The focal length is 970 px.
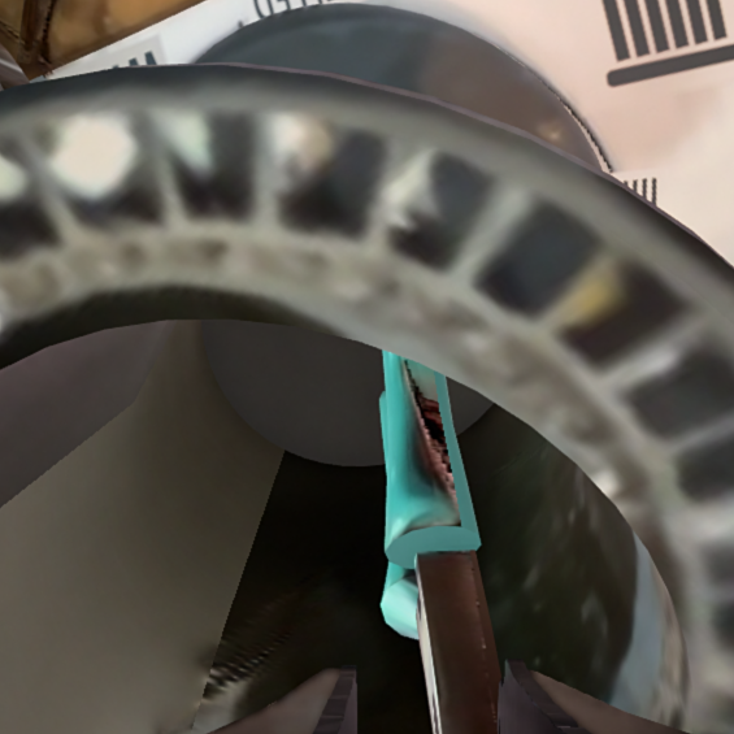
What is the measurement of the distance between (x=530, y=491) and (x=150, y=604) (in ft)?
0.30

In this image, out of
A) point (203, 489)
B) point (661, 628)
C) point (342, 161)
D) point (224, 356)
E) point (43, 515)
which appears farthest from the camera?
point (224, 356)

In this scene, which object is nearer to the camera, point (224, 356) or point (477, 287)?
point (477, 287)

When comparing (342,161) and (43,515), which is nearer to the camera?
(342,161)

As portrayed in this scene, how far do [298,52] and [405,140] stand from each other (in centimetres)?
17.0

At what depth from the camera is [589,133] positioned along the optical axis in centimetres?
26.9

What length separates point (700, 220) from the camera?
0.28m

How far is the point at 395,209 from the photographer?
105 millimetres

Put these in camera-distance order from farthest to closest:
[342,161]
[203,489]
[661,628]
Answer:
1. [203,489]
2. [661,628]
3. [342,161]

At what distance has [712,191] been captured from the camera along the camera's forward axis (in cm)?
27.3

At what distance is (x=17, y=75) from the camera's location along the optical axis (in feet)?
0.83

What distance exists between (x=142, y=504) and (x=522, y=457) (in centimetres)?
9.3

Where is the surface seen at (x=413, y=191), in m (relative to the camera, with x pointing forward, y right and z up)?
(0.104, 0.005, 0.019)

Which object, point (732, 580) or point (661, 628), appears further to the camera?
point (661, 628)

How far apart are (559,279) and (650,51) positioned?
0.18 meters

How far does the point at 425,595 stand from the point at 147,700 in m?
0.06

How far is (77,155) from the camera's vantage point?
10.5cm

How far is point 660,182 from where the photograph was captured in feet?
0.90

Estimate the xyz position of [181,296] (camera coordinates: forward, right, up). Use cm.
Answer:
(11.2, -2.1, 0.8)

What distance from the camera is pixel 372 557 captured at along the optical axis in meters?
0.26

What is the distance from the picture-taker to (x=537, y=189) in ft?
0.34

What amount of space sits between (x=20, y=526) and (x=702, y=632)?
11.7 cm

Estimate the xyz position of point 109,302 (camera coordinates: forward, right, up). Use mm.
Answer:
(113, -30, 8)
